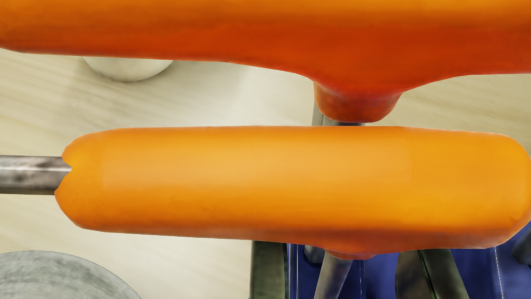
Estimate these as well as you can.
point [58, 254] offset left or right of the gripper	Left by 10 cm
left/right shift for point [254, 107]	Left by 2 cm
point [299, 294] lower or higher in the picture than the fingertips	Lower
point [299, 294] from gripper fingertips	7 cm
